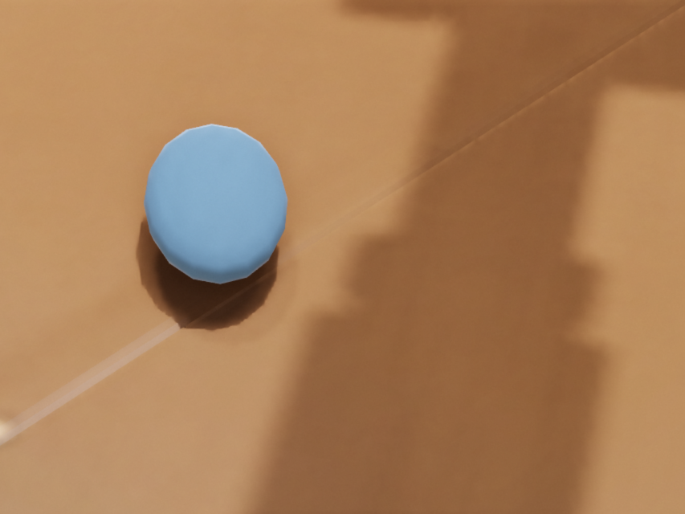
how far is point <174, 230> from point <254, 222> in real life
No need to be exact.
~2 centimeters
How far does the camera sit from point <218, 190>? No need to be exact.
~58 centimeters
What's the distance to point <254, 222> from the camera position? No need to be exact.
~58 centimeters
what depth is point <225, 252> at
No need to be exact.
~57 centimeters
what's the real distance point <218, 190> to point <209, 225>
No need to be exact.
~1 centimeter
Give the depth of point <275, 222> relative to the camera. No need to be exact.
~58 centimeters
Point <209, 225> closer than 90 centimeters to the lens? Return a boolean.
true
